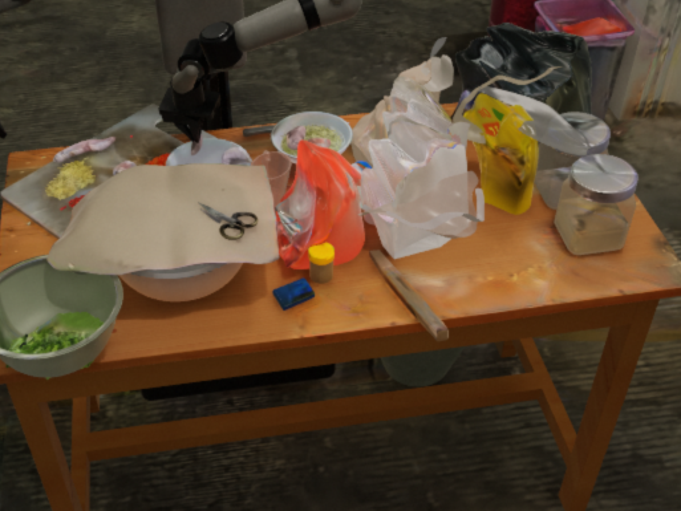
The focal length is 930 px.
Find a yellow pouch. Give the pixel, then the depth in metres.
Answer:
(497, 146), 1.690 metres

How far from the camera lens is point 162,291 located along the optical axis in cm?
151.8

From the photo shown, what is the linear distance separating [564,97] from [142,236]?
829mm

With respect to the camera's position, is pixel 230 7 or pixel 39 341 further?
pixel 230 7

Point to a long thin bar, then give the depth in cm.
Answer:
(408,299), 156.3 cm

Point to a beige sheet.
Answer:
(132, 202)

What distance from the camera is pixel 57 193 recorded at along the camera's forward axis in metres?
1.758

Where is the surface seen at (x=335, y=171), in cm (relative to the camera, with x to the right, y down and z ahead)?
(-0.9, -14.4, 161.2)

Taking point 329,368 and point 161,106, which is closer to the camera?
point 161,106

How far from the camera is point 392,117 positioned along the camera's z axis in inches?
65.28

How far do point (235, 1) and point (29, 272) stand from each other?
664 mm

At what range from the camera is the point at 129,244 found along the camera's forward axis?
1.508 metres

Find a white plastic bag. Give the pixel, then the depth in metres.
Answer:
(416,193), 1.614 metres

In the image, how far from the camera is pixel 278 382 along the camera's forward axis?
7.629 ft

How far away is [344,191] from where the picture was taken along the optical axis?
160.0 centimetres

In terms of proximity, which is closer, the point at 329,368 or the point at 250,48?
the point at 250,48

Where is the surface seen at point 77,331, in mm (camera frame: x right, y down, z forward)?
(-422, 122, 1478)

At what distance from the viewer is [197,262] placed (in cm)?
147.3

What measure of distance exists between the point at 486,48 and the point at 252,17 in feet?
1.662

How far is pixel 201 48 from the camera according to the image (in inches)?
62.91

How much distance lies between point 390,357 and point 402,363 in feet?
0.106
